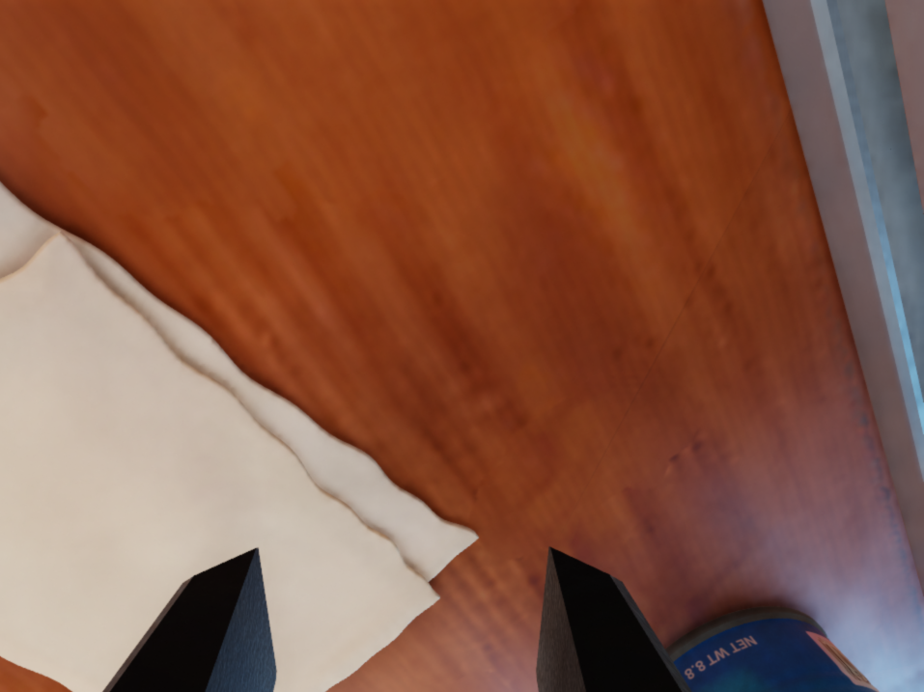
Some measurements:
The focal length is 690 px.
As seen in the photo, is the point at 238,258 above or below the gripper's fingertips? above
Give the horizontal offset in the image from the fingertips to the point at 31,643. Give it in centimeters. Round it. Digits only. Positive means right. -7
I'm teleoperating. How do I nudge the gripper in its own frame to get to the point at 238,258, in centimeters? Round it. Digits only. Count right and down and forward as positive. (-3, -4, 4)
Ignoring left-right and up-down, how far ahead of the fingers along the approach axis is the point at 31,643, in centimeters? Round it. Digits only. 2
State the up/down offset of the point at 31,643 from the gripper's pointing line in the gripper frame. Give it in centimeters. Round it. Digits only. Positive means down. 3
